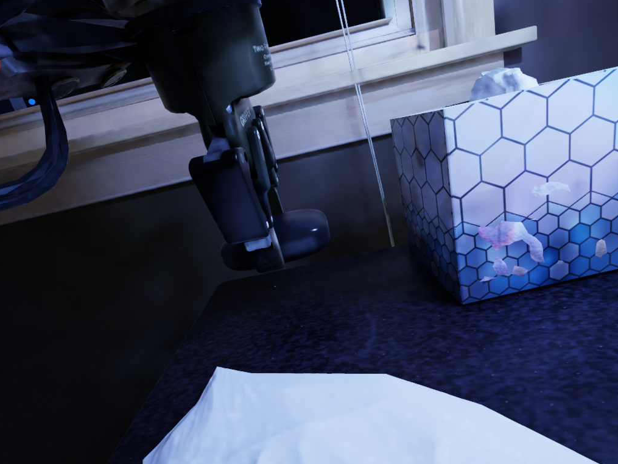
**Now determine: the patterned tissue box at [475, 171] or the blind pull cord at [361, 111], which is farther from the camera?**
the blind pull cord

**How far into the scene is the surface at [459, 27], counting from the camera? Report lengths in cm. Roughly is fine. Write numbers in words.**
thirty-seven centimetres

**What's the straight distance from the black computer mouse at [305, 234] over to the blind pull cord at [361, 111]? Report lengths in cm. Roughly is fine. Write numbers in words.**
twenty-one centimetres

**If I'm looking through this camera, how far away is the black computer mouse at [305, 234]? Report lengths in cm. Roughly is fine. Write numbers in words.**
twenty-four centimetres

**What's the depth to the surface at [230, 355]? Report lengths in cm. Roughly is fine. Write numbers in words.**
twenty-three centimetres

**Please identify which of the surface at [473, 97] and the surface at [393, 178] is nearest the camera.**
the surface at [473, 97]

